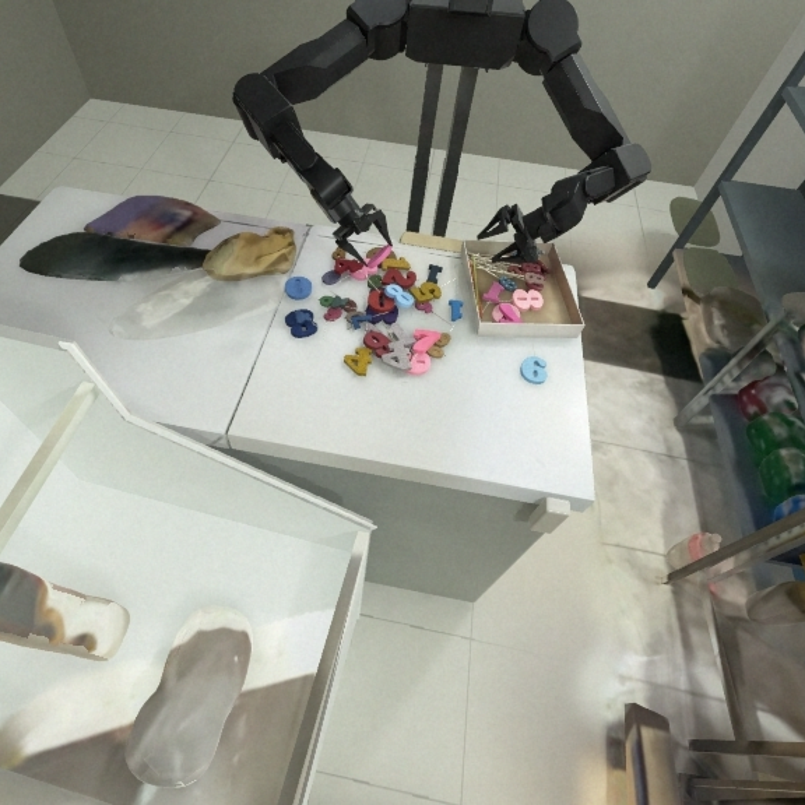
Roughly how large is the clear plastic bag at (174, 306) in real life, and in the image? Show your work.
Actual size ≈ 41.6 cm
Opposite edges: (109, 325), (286, 276)
Apparent size = √((286 − 109)² + (325 − 276)²) = 184 px
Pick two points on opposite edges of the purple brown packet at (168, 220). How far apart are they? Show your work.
Actual size ≈ 28.3 cm
Opposite edges: (107, 212), (215, 227)
Apparent size = √((215 − 107)² + (227 − 212)²) = 109 px
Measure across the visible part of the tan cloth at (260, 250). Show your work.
Actual size ≈ 21.2 cm
Opposite edges: (209, 252), (296, 249)
Apparent size = √((296 − 209)² + (252 − 249)²) = 87 px
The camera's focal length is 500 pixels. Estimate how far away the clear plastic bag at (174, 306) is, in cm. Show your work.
Distance = focal length × actual size / apparent size = 500 × 41.6 / 184 = 113.0 cm
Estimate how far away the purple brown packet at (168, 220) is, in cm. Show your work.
Distance = focal length × actual size / apparent size = 500 × 28.3 / 109 = 129.8 cm
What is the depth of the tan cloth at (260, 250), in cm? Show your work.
Distance = focal length × actual size / apparent size = 500 × 21.2 / 87 = 121.8 cm
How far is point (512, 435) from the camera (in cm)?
102.4
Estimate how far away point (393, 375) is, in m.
1.095
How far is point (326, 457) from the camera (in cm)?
100.1
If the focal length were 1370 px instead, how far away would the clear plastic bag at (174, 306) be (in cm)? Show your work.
Distance = focal length × actual size / apparent size = 1370 × 41.6 / 184 = 309.7 cm
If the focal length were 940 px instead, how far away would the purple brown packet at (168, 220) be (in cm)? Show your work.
Distance = focal length × actual size / apparent size = 940 × 28.3 / 109 = 244.1 cm
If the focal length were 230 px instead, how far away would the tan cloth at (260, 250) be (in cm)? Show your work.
Distance = focal length × actual size / apparent size = 230 × 21.2 / 87 = 56.0 cm
